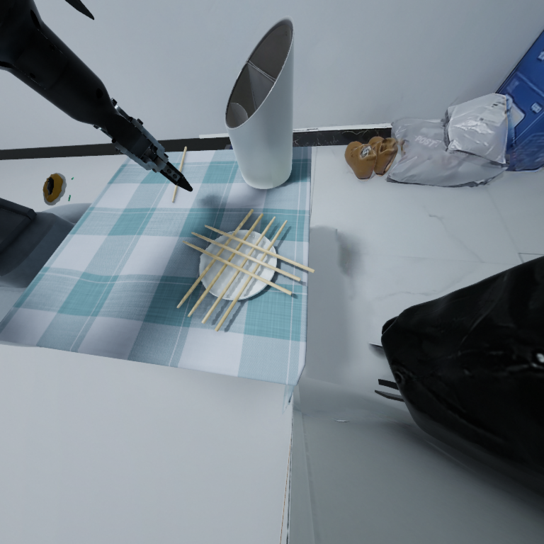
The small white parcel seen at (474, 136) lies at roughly 73.0 centimetres from the camera.
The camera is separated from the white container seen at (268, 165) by 29.8 centimetres.
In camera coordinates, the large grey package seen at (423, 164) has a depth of 81.9 centimetres.
